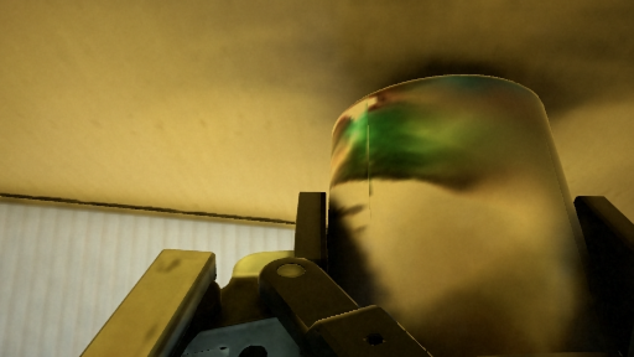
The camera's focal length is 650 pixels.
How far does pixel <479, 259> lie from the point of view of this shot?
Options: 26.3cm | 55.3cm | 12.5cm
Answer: 12.5cm
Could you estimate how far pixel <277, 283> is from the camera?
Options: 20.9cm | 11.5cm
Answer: 11.5cm
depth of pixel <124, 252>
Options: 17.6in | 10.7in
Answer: 10.7in
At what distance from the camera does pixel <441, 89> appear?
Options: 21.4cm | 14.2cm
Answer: 14.2cm
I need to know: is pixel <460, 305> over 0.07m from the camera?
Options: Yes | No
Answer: Yes
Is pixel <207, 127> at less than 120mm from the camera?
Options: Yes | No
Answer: No
